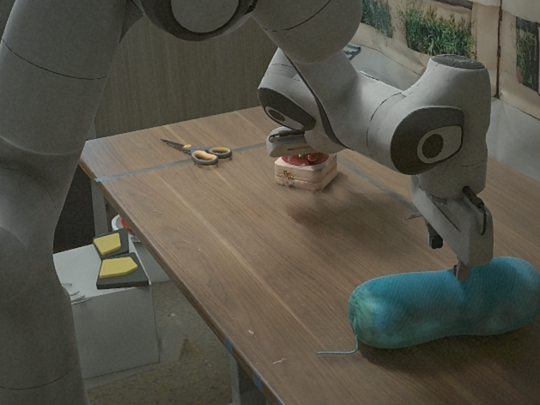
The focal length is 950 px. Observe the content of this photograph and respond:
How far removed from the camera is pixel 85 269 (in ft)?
9.186

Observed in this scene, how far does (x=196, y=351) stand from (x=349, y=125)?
5.859 feet

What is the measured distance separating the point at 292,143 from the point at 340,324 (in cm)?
38.1

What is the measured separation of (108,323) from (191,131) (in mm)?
824

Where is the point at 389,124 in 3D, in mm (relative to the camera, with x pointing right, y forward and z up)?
(144, 1155, 94)

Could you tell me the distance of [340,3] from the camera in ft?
3.275

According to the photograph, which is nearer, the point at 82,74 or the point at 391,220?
the point at 82,74

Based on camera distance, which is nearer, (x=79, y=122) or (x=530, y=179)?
(x=79, y=122)

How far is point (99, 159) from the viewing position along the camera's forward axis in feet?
6.605

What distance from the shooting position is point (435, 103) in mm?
1165

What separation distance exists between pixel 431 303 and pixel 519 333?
6.36 inches

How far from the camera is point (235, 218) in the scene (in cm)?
174.3

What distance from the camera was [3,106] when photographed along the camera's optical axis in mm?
933

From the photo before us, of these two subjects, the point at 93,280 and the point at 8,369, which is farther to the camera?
the point at 93,280

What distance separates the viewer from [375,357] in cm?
134.2

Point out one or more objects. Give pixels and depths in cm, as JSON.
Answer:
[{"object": "pink jewelry box", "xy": [295, 178], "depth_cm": 183.7}, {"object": "scissors", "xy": [214, 155], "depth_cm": 196.2}]

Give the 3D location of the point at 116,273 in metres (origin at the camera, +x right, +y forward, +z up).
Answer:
(-0.437, 2.715, -0.202)

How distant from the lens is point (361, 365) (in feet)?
4.346
